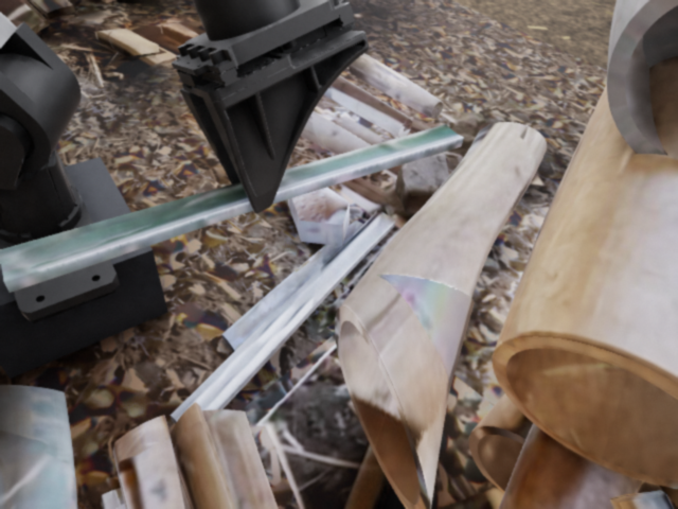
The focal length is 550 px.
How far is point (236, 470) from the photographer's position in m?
0.38

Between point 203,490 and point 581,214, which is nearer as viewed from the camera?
point 581,214

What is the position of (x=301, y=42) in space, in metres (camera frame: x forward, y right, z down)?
(0.311, -0.021, -0.121)

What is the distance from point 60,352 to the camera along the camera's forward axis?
0.48 metres

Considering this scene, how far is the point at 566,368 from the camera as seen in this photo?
1.110ft

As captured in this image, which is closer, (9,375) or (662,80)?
(662,80)

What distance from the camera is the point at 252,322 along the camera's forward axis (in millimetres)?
519

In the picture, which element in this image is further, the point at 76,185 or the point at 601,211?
the point at 76,185

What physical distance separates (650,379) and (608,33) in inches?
40.24

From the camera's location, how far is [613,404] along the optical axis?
1.067 ft

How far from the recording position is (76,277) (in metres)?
0.42

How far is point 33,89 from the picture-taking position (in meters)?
0.36

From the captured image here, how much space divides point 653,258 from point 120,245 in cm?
27.7

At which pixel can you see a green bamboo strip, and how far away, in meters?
[78, 255], 0.302 meters

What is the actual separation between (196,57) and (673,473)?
1.120 ft

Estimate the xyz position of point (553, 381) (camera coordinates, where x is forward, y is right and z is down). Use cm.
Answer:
(33.2, 13.1, 7.7)

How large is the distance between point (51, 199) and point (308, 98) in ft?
0.76

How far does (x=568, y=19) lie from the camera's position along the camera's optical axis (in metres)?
1.08
